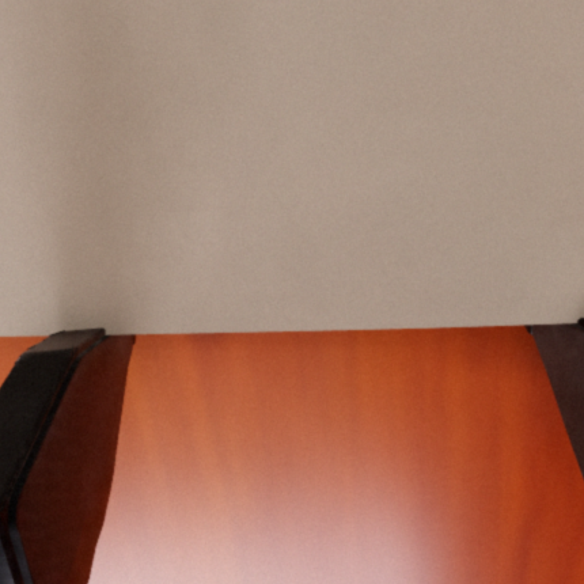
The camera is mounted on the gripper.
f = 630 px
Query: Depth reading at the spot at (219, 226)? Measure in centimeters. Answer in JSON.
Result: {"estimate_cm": 8.5}
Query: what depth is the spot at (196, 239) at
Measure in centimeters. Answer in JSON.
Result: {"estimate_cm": 8.6}
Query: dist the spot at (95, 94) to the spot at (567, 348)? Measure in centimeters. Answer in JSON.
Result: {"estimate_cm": 7.6}
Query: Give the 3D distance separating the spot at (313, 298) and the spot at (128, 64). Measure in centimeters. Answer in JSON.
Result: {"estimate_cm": 4.0}
